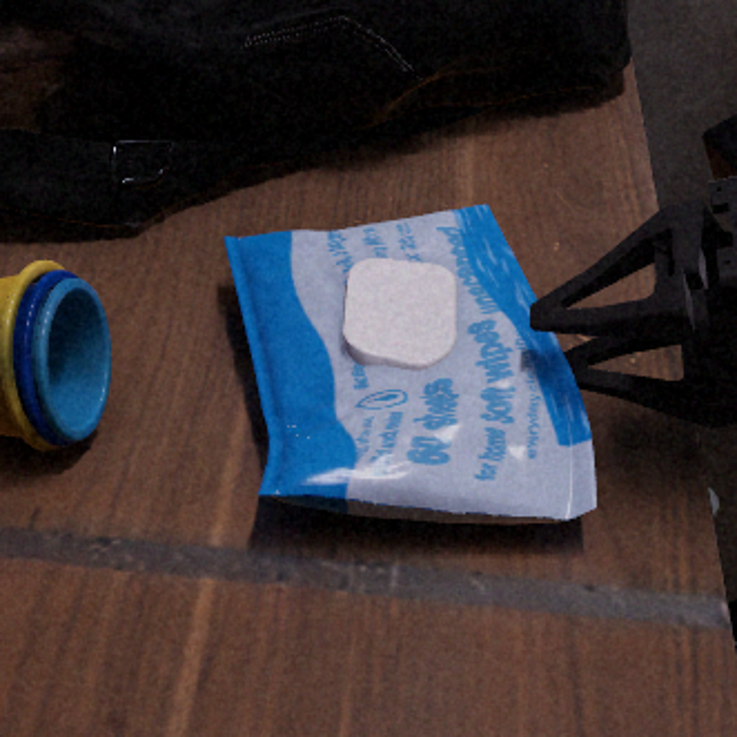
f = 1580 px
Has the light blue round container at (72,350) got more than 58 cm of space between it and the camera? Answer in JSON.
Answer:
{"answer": true}
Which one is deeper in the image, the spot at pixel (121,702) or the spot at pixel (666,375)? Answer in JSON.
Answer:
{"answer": "spot at pixel (666,375)"}
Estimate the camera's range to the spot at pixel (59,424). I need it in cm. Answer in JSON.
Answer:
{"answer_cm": 70.0}
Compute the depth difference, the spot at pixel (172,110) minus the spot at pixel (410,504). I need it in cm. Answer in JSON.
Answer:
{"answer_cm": 21.3}
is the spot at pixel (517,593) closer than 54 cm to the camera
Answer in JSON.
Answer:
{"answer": false}
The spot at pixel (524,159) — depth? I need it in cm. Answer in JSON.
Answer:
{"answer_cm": 97.6}
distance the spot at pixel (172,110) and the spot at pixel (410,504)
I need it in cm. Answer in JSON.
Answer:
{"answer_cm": 32.2}
